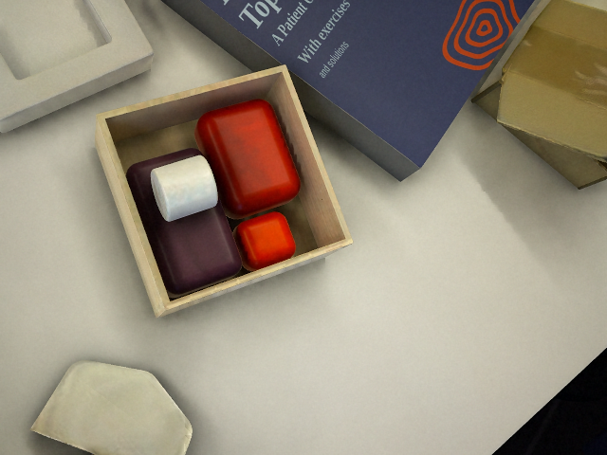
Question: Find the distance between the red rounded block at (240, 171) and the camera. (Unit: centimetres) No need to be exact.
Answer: Roughly 51cm.

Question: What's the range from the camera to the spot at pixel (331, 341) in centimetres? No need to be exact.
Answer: Roughly 55cm.

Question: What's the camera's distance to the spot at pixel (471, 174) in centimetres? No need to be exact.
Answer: Roughly 60cm.

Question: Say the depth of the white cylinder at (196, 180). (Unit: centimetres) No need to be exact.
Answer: Roughly 46cm.

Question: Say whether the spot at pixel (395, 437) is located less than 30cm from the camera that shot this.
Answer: No.

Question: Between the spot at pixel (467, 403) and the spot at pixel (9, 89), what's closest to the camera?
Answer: The spot at pixel (9, 89).

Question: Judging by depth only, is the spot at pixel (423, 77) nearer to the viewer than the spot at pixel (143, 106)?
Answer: No.

